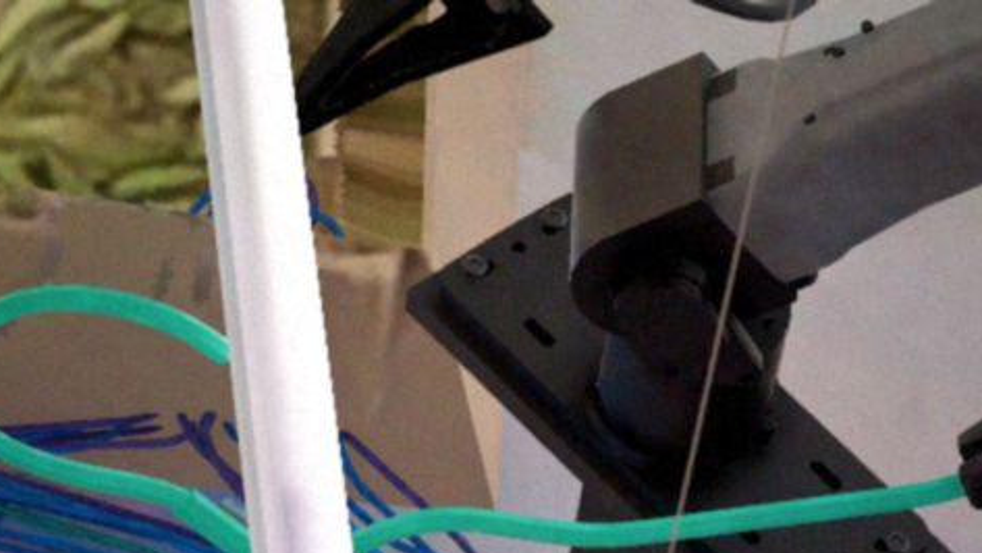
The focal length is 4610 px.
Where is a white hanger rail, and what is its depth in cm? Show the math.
Location: (270, 314)
Edge pixels: (247, 505), (344, 493)
Size in the image = √((344 − 247)² + (505 − 493)²) = 98 px
Actual size ≈ 2.0 cm
Distance from the camera = focal length × actual size / size in the image = 4610 × 2.0 / 98 = 94.1 cm
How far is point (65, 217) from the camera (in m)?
2.67
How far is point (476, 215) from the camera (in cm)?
289.0
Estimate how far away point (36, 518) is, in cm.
286.4
